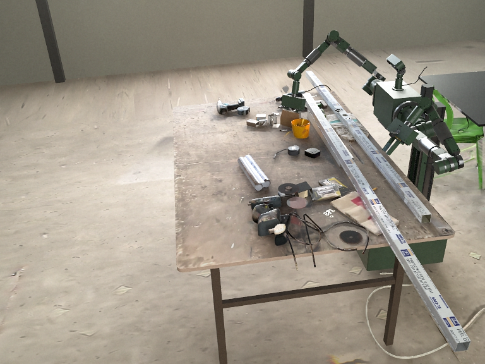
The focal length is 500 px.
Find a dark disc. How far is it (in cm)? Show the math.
Pixel: (343, 238)
Opposite edges: (339, 237), (362, 237)
Apparent size = 362 - 339 = 23 px
Real size: about 10.1 cm
Depth = focal length * real size / apparent size = 500 * 10.1 / 23 = 219.6 cm
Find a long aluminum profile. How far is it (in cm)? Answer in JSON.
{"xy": [427, 289], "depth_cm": 188.2}
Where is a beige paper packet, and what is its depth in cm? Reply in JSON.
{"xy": [350, 207], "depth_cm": 239.9}
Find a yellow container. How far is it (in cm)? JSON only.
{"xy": [300, 131], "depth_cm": 307.9}
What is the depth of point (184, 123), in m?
3.395
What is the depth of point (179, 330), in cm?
290.6
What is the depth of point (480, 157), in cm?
390.8
